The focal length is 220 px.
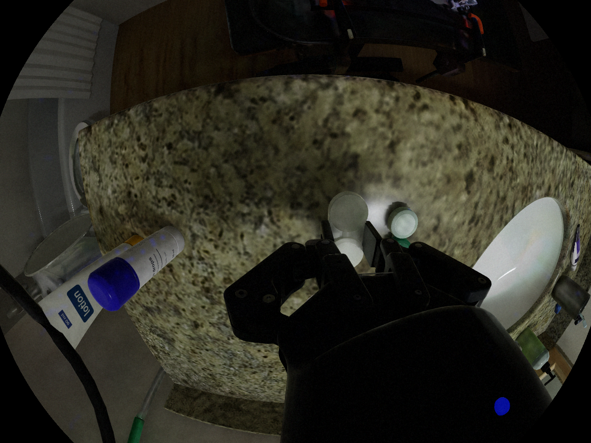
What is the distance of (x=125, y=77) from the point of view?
0.836 meters

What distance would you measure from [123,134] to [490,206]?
1.454 ft

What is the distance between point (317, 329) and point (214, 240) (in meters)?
0.176

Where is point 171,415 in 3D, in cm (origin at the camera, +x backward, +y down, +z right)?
(-28.8, 43.9, -27.9)

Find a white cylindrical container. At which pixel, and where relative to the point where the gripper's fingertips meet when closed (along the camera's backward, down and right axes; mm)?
[146, 259], offset (18, 24, -170)

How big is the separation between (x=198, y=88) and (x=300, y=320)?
0.681ft

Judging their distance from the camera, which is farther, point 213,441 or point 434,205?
point 213,441

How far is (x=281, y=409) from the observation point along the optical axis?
33.6 centimetres

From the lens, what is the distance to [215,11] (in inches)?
28.30

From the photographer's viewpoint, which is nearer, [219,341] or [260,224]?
[260,224]

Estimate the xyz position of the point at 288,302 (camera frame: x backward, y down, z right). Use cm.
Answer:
(-24.1, 9.5, -0.8)

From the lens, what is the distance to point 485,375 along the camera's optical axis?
0.77 inches

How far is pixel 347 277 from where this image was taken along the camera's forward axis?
0.086 metres

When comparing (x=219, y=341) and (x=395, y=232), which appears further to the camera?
(x=219, y=341)

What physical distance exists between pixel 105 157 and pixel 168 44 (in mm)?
1205

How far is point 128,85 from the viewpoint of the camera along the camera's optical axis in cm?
85.8

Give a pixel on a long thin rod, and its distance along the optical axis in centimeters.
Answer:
(153,390), 29.4 centimeters

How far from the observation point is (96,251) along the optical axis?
0.612 meters

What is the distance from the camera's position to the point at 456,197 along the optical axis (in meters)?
0.188
